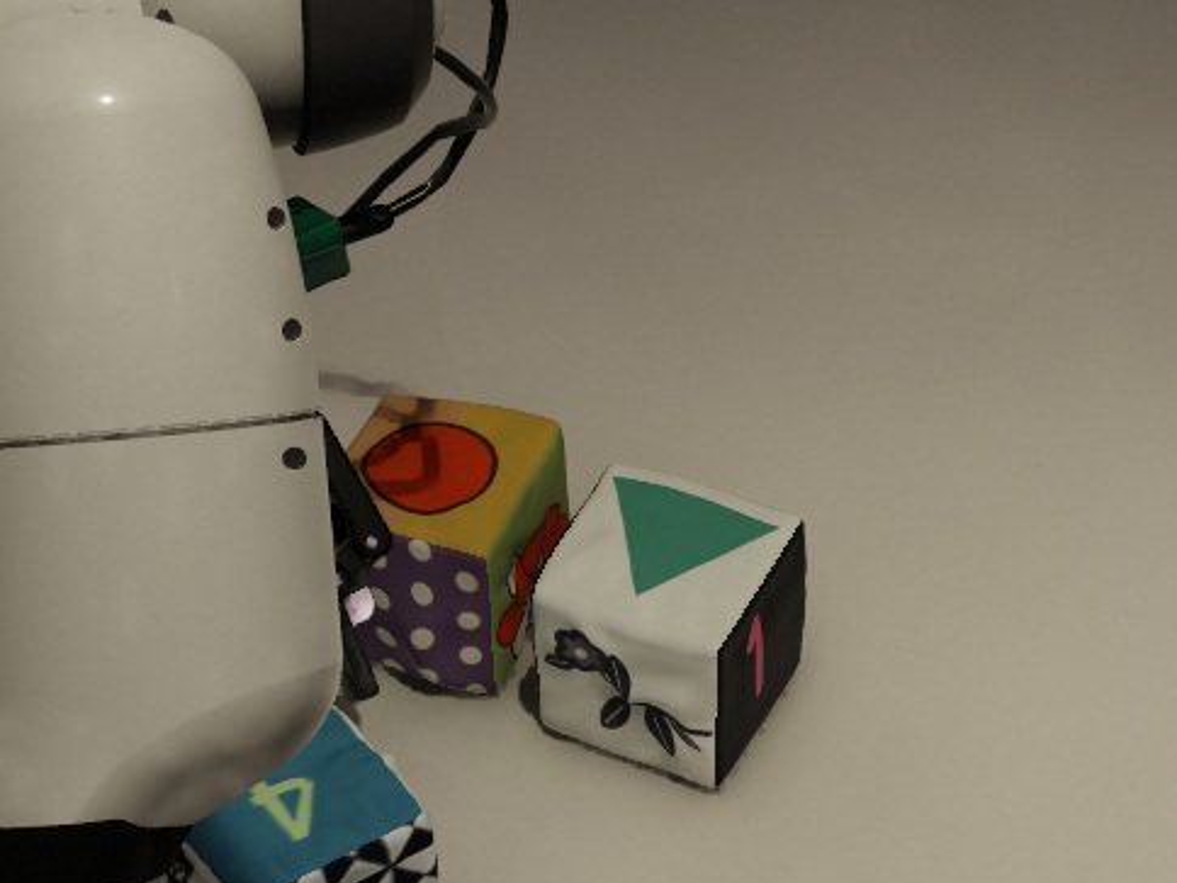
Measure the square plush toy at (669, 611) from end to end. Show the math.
Real size ≈ 10.5 cm
Edges: (618, 753), (714, 489)
Size in pixels = √((714 − 618)² + (753 − 489)²) = 281 px
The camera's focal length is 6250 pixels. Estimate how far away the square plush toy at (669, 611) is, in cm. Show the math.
Depth = focal length × real size ÷ size in pixels = 6250 × 10.5 ÷ 281 = 233.5 cm
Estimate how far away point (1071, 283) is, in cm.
251.2
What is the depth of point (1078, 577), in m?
2.40
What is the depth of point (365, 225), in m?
2.17
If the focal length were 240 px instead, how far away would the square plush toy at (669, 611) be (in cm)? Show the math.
Depth = focal length × real size ÷ size in pixels = 240 × 10.5 ÷ 281 = 9.0 cm
